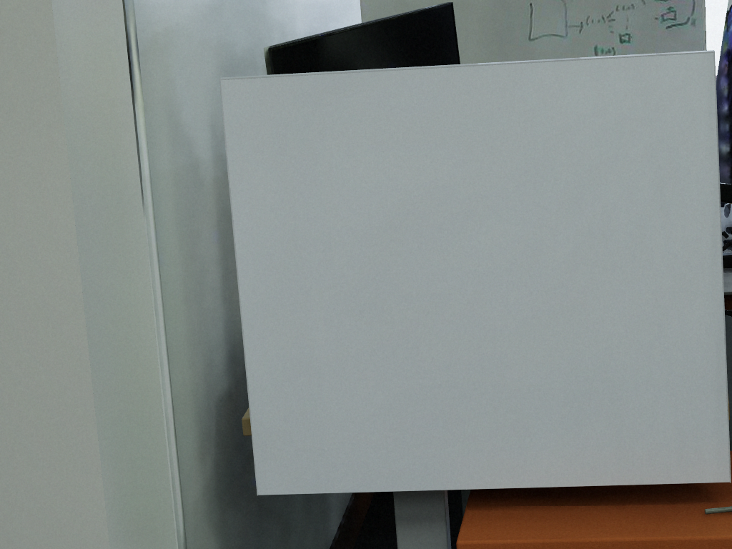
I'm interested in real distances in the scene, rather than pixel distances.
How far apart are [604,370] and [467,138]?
0.400 metres

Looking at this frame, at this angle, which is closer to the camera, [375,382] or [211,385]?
[375,382]

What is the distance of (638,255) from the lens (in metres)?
3.240

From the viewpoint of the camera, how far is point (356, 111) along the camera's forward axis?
323.8 centimetres

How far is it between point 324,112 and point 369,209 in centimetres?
15.7

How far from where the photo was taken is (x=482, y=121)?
3219 millimetres

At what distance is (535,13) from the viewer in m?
4.564

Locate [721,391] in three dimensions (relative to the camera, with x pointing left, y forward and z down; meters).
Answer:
(-0.521, 3.275, 0.171)

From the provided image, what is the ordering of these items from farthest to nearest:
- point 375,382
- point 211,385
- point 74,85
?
point 211,385, point 375,382, point 74,85

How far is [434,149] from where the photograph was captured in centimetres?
323.8

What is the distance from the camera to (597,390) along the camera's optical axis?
3298 mm

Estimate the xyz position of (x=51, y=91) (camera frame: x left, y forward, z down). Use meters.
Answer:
(0.440, 3.132, -0.257)

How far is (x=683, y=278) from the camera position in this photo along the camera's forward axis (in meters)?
3.240

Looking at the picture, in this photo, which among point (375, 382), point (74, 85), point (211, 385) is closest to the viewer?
point (74, 85)

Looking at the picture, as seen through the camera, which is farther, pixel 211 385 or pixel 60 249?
pixel 211 385

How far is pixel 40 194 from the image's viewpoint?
3.171 metres

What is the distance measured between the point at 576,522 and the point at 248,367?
1.777 ft

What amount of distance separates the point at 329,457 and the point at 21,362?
48.8 centimetres

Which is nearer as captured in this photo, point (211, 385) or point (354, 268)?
point (354, 268)

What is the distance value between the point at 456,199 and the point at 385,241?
0.123 metres

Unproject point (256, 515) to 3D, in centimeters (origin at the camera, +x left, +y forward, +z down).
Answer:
(18.9, 387.1, 41.8)

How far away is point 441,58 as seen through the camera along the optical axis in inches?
158.71

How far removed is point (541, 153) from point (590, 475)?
0.494 m
